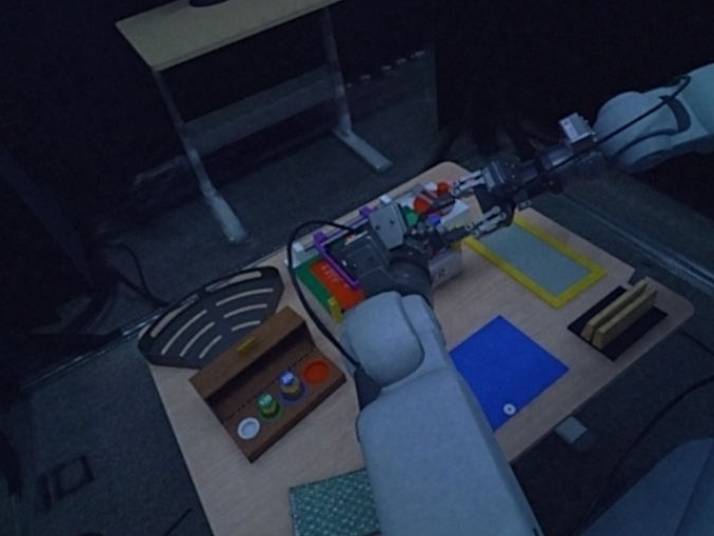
| the yellow bordered panel seen at 514,254 distance from lens | 92cm |
| the red panel seen at 342,291 distance from lens | 84cm |
| the case seen at 282,333 distance from the red panel seen at 342,291 | 15cm |
| relative depth the spot at pixel 71,254 wrt the slotted corner shelf tray seen at 227,323 | 87cm |
| the case seen at 282,333 camera depth | 75cm |
| the spot at pixel 403,492 z-depth | 33cm |
| the spot at pixel 414,183/the wooden holder seen at 635,317 farther from lens | the spot at pixel 414,183 |
| more distant: the spot at pixel 299,390 or the spot at pixel 499,55 | the spot at pixel 499,55 |
